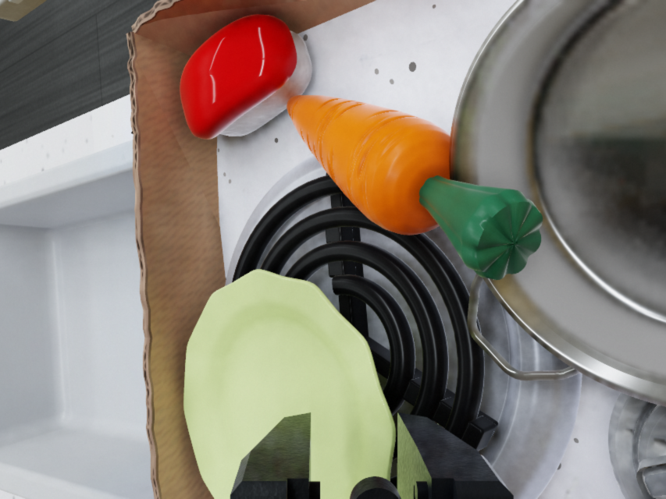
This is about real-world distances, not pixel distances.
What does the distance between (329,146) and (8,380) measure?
37.5 cm

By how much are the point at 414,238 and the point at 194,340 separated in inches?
3.71

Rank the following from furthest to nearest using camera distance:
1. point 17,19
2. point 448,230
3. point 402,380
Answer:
point 17,19
point 402,380
point 448,230

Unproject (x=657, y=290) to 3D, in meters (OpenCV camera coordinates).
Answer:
(0.079, 0.010, 0.163)

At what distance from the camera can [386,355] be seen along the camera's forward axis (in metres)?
0.21

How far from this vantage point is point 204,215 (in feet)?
0.86

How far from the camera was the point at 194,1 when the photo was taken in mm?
221

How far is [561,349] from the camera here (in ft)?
0.51

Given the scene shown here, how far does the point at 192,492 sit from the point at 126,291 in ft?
0.71

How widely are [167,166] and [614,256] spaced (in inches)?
6.24

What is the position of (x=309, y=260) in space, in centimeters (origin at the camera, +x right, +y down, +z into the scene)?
(-0.8, 0.4, 21.5)

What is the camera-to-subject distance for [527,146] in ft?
0.56

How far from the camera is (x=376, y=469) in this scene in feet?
0.61

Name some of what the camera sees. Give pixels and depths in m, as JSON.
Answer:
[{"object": "red white toy food", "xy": [237, 60], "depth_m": 0.222}, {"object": "carrot", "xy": [376, 152], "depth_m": 0.160}]

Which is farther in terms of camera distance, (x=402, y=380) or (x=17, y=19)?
(x=17, y=19)

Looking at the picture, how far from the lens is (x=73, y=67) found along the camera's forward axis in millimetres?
1421

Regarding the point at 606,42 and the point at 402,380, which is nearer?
the point at 606,42

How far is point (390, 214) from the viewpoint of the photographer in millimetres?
162
